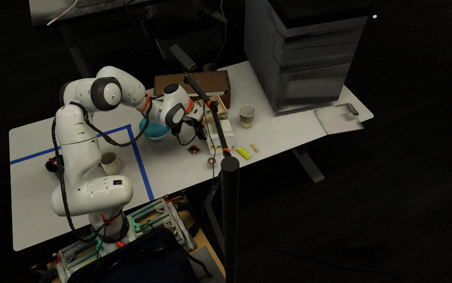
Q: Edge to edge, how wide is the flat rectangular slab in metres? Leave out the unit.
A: 0.22
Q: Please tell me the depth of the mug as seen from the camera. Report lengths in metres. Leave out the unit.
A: 1.58
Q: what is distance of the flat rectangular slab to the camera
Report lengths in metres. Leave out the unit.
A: 1.86
